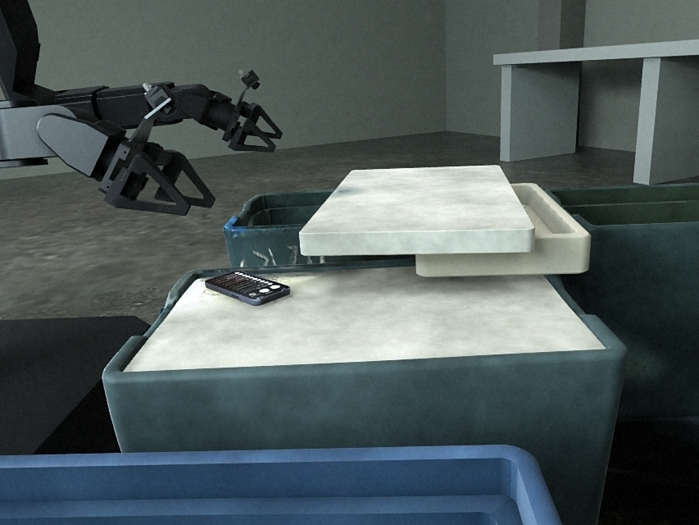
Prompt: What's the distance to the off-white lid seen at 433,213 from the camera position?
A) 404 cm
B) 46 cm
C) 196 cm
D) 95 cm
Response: D)

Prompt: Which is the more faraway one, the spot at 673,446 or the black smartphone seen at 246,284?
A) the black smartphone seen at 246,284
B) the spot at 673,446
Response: B)

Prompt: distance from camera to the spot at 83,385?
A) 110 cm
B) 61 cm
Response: A)

